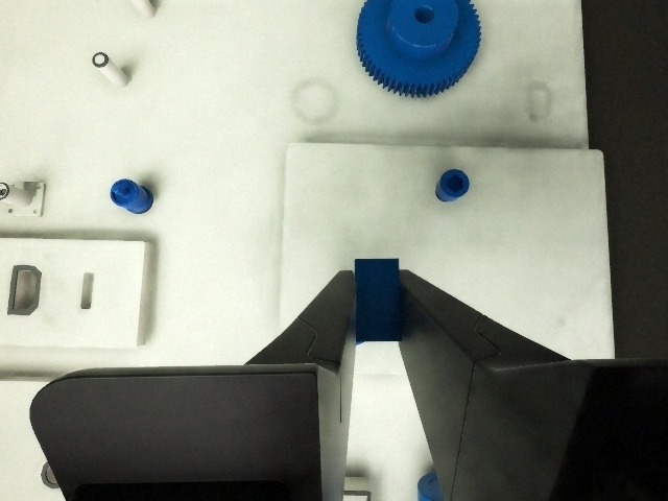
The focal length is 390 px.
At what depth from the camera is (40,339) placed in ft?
0.59

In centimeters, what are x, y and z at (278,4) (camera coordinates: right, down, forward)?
(-3.0, -13.1, 20.8)

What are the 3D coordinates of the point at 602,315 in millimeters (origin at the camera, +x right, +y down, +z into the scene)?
(121, 29, 175)

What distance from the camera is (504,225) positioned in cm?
18.0

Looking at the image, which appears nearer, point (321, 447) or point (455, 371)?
point (321, 447)

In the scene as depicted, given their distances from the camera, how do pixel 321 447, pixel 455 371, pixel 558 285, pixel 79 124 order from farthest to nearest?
pixel 79 124
pixel 558 285
pixel 455 371
pixel 321 447

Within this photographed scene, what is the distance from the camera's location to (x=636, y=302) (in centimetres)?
19.5

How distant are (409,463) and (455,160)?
0.14 m

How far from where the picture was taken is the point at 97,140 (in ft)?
0.65

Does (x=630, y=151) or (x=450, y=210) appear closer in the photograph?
(x=450, y=210)

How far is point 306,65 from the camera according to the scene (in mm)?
204

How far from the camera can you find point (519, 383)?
49 mm

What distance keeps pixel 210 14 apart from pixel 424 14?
11.2cm

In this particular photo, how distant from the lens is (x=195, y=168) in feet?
0.65

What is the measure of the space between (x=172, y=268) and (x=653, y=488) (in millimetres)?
190

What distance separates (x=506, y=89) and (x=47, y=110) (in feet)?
0.78

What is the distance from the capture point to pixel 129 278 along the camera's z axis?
182mm
